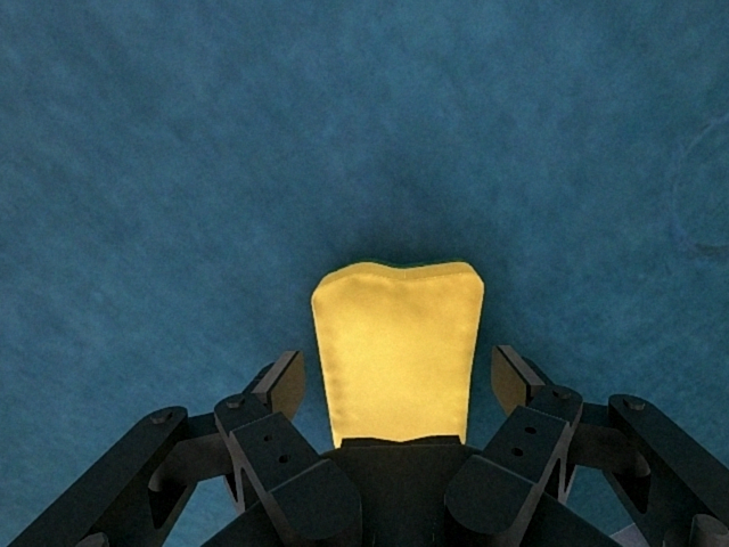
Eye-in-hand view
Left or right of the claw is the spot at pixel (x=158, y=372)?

left

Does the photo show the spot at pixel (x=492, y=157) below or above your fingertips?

above

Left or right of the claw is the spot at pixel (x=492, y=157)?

right

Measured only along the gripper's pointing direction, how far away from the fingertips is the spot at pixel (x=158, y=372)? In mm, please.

27 millimetres

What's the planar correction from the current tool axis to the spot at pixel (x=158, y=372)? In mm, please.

left 134 millimetres and down 18 millimetres

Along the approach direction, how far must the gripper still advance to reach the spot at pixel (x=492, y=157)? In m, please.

0.010 metres

